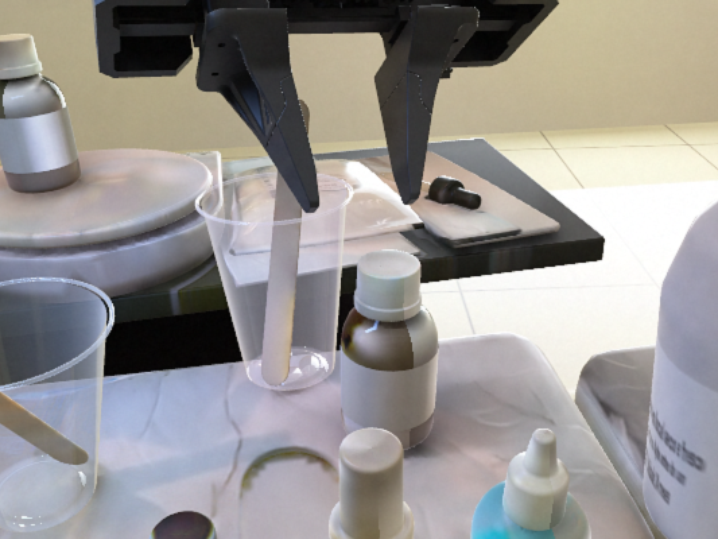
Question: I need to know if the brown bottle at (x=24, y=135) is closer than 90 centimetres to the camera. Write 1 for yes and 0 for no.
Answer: 1

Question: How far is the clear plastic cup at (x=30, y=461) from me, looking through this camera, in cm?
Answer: 29.1

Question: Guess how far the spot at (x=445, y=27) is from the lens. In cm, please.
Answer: 32.1

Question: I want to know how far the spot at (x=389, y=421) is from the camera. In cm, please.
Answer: 34.1

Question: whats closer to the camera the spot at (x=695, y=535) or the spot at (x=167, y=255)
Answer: spot at (x=695, y=535)

